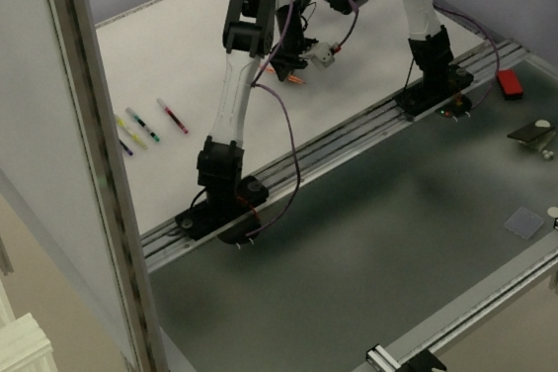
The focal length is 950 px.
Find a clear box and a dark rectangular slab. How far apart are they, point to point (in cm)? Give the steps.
Clear box: at (518, 222), depth ~ 194.4 cm
Dark rectangular slab: at (534, 131), depth ~ 210.8 cm
Offset in the image plane ~ 20.1 cm
Depth offset = 210.8 - 194.4 = 16.4 cm
Total distance = sqrt(offset in the image plane**2 + depth offset**2) = sqrt(20.1**2 + 16.4**2) = 25.9 cm
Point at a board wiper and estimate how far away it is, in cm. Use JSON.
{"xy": [508, 80], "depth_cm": 226.3}
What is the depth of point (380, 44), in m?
2.433
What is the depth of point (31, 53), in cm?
151.1
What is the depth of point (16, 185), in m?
2.151
